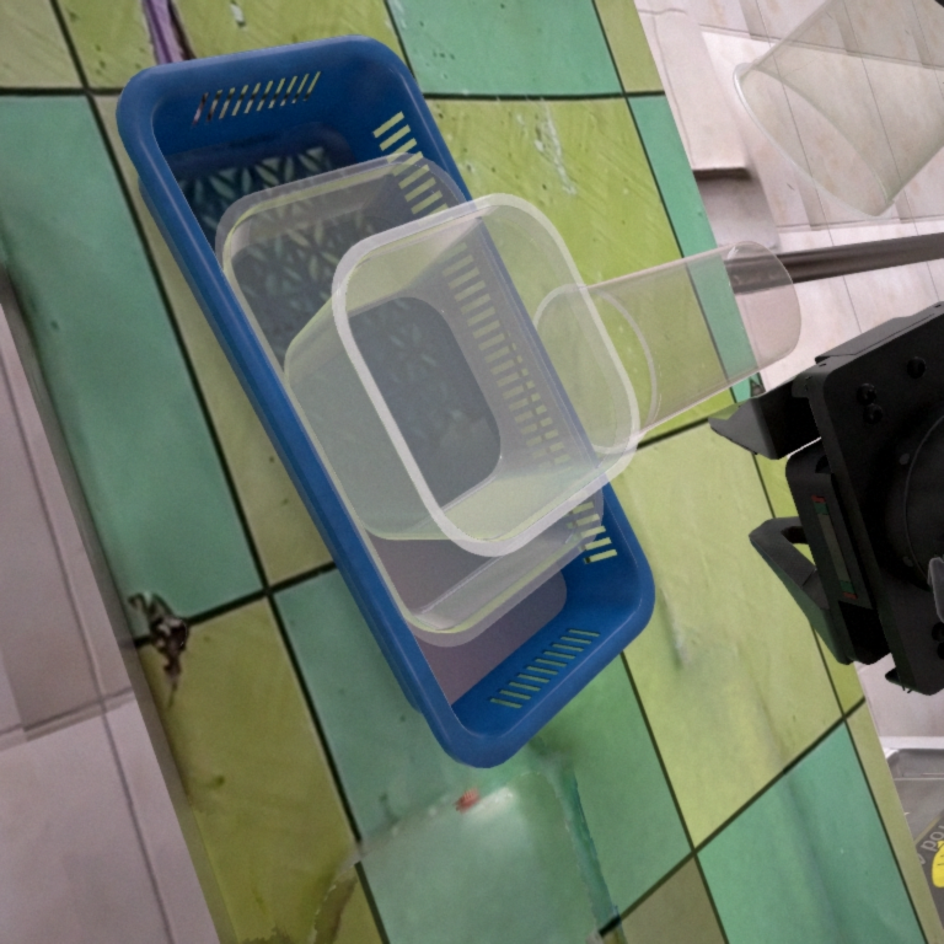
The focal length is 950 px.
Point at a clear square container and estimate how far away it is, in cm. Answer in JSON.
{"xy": [439, 403], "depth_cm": 47.6}
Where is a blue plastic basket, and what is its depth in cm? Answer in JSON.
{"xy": [363, 94], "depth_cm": 47.4}
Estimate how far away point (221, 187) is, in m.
0.44
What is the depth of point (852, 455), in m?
0.26
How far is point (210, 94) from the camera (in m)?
0.41
